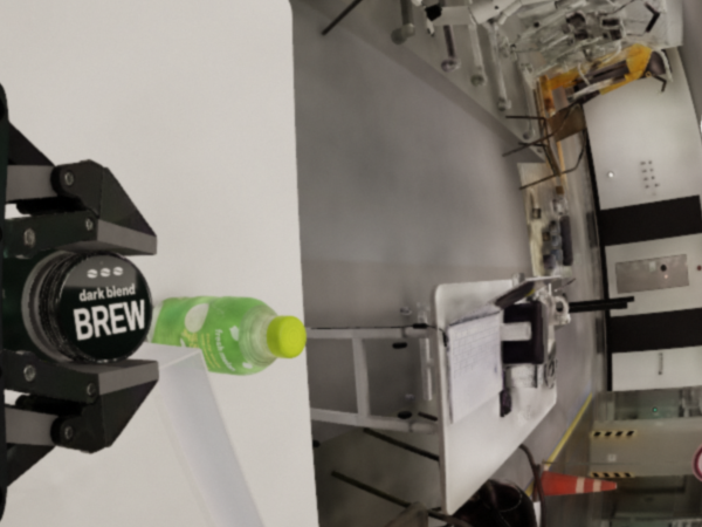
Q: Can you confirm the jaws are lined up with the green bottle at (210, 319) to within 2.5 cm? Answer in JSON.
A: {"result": false}
